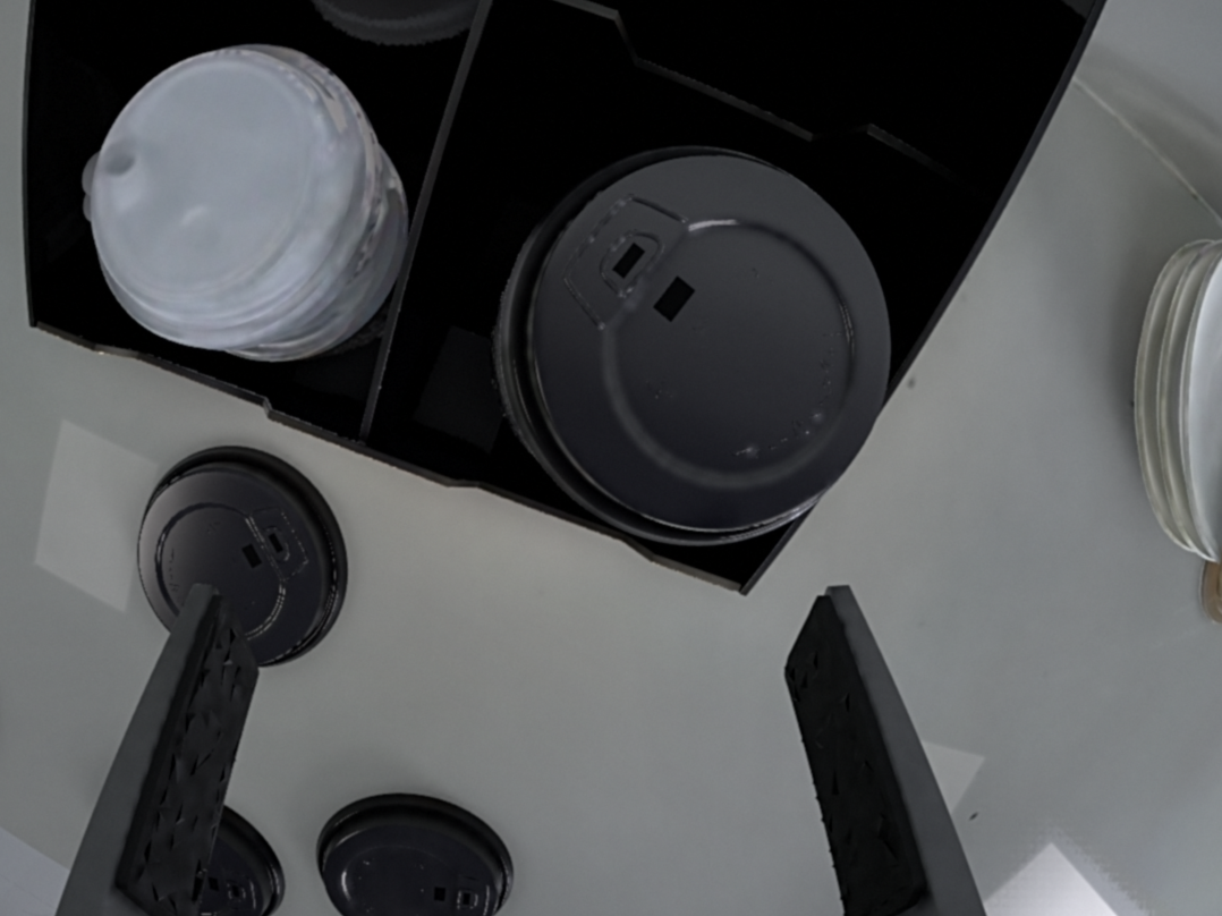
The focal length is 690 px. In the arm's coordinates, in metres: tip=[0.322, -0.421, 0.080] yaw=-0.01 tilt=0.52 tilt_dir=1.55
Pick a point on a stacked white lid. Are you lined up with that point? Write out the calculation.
Stacked white lid: pixel (186, 175)
Where the gripper would land: (520, 493)
Error right in the picture ≈ -0.090 m
Error up in the picture ≈ 0.100 m
Picture right, in the arm's axes = (cos(yaw), sin(yaw)) = (cos(-0.01), sin(-0.01)) = (1.000, -0.010)
Picture up, in the arm's axes = (-sin(yaw), cos(yaw)) = (0.010, 1.000)
Move = error right × picture right + error up × picture up = -0.090 × (1.000, -0.010) + 0.100 × (0.010, 1.000) = (-0.089, 0.101) m
Goal = tip + move = (0.322, -0.421) + (-0.089, 0.101) = (0.233, -0.320) m
Length of the move = √((-0.089)² + 0.101²) = 0.135 m
Lined up (within 0.02 m)? 0.135 ≥ 0.02, so no
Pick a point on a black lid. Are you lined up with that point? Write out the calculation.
Black lid: pixel (716, 369)
Where the gripper would land: (520, 493)
Error right in the picture ≈ 0.040 m
Error up in the picture ≈ 0.045 m
Picture right, in the arm's axes = (cos(yaw), sin(yaw)) = (cos(-0.01), sin(-0.01)) = (1.000, -0.010)
Picture up, in the arm's axes = (-sin(yaw), cos(yaw)) = (0.010, 1.000)
Move = error right × picture right + error up × picture up = 0.040 × (1.000, -0.010) + 0.045 × (0.010, 1.000) = (0.040, 0.045) m
Goal = tip + move = (0.322, -0.421) + (0.040, 0.045) = (0.362, -0.376) m
Length of the move = √(0.040² + 0.045²) = 0.060 m
Lined up (within 0.02 m)? 0.060 ≥ 0.02, so no
